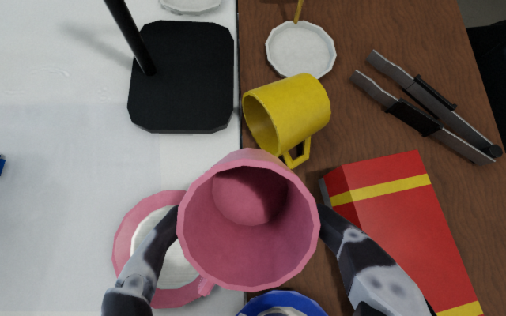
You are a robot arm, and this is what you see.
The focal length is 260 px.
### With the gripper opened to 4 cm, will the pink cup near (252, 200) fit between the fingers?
No.

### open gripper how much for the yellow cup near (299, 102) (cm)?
7.7 cm.

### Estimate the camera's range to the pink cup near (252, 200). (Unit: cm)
16.4 cm.

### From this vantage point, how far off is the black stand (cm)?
25.6 cm.

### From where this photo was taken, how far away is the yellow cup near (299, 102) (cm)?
20.3 cm.

